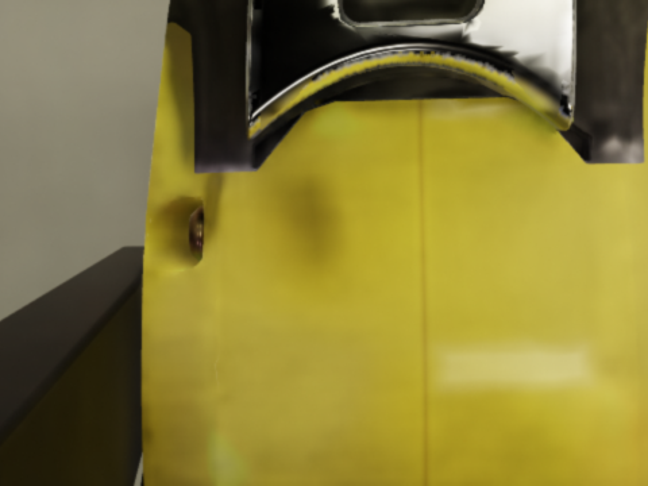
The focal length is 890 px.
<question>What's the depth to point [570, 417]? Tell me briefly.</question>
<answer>In camera coordinates, point [570, 417] has a depth of 6.5 centimetres.</answer>
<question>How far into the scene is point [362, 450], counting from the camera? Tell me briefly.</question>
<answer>Point [362, 450] appears at a camera distance of 6.4 centimetres.</answer>
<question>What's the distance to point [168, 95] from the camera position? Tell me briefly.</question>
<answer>Along the camera's viewing axis, point [168, 95] is 7.1 centimetres out.</answer>
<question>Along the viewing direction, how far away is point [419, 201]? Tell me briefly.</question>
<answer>In camera coordinates, point [419, 201] has a depth of 6.6 centimetres.</answer>
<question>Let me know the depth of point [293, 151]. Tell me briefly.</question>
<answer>From where the picture was taken, point [293, 151] is about 6.7 centimetres away.</answer>
